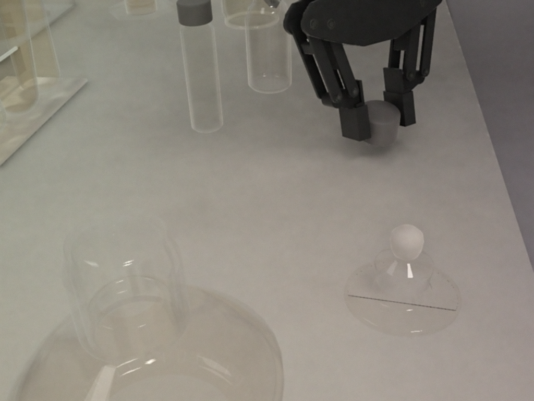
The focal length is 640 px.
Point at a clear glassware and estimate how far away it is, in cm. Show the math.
Position in the image: (144, 316)
Edge pixels: (105, 210), (147, 359)
Size in the image = √((147 - 105)² + (359 - 210)²) = 155 px
Physical size ≈ 4.4 cm
Depth = focal length · physical size / size in the image = 640 · 4.4 / 155 = 18.2 cm
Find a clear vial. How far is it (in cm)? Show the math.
Position in the image: (197, 83)
Edge pixels: (196, 26), (208, 132)
Size in the image = √((208 - 196)² + (132 - 26)²) = 107 px
Physical size ≈ 6.8 cm
Depth = focal length · physical size / size in the image = 640 · 6.8 / 107 = 40.7 cm
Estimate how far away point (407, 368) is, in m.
0.244
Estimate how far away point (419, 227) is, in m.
0.318
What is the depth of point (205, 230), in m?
0.325
